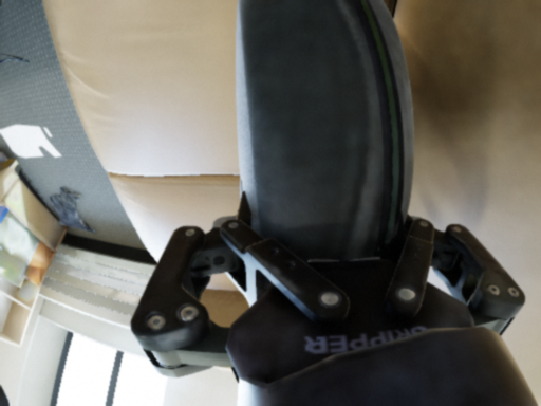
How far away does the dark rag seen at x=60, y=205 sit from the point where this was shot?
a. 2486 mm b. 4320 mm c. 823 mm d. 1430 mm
d
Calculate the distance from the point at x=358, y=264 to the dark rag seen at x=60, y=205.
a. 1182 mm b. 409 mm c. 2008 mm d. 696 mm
c
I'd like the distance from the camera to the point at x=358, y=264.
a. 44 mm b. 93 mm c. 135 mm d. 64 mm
b
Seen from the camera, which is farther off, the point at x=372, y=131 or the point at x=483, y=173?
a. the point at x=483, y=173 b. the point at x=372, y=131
a
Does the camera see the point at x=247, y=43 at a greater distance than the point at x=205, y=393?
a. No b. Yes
a
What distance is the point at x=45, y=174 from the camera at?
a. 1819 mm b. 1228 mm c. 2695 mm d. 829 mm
b
